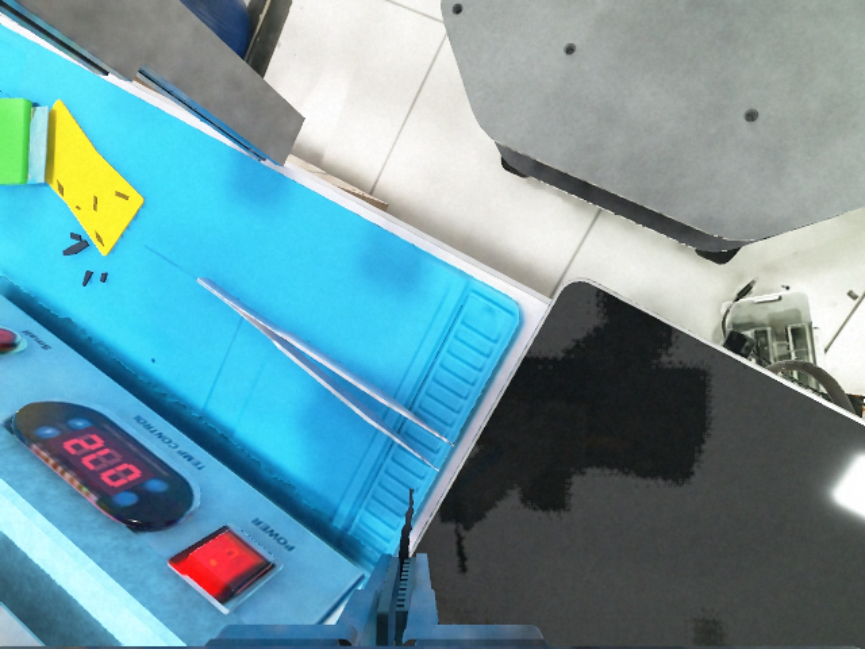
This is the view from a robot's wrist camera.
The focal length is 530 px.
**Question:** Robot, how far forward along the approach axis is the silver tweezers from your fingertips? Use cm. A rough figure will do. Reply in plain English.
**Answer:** 3cm more.

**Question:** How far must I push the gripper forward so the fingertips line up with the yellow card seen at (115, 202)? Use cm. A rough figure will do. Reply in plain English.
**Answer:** That'd be 5cm.

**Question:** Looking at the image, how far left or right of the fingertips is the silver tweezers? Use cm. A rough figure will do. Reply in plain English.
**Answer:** Close to 5cm left.

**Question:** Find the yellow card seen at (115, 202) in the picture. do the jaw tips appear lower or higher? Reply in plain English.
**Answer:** In the picture, the jaw tips appear lower than the yellow card seen at (115, 202).

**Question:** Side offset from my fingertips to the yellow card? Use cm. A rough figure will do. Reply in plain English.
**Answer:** 14cm left, roughly.

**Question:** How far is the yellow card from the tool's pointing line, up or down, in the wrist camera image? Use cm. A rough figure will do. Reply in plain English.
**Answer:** Nudge it 16cm up.

